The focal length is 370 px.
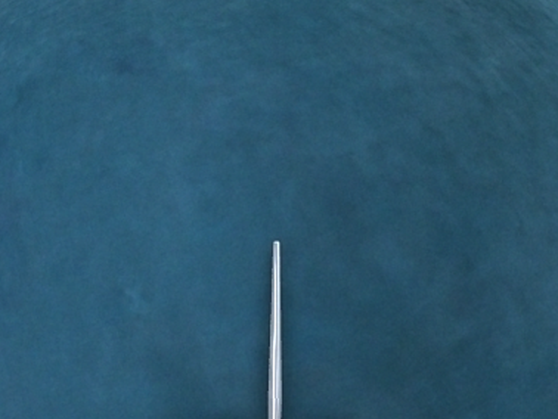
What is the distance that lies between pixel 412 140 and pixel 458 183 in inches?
1.12

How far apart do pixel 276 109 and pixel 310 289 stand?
0.081 metres

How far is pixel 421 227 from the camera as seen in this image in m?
0.147

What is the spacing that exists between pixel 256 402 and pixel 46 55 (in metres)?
0.218

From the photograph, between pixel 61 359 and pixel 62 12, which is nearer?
pixel 61 359

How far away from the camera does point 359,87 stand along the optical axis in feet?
0.556

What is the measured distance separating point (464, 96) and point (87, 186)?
0.188 metres

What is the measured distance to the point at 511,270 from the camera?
14.1 centimetres

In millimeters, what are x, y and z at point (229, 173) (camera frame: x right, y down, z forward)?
(-21, -15, 155)

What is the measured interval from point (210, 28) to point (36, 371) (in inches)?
7.42

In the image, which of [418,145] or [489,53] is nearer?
[418,145]

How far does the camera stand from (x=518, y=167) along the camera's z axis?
15.7 cm

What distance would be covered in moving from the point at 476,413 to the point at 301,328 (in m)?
0.083

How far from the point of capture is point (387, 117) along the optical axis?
6.47 inches

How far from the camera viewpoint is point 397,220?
0.148 metres

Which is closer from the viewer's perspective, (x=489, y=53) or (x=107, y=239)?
(x=107, y=239)

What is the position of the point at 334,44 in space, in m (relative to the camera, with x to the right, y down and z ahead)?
(0.029, -0.085, 0.178)

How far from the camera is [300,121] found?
16.3 centimetres

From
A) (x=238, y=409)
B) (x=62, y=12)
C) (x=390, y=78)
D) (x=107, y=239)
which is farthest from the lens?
(x=62, y=12)

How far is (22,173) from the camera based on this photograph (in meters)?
0.156

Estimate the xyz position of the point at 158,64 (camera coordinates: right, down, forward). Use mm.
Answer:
(-61, -75, 175)

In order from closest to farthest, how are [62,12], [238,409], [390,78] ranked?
1. [238,409]
2. [390,78]
3. [62,12]

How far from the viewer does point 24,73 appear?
178 mm
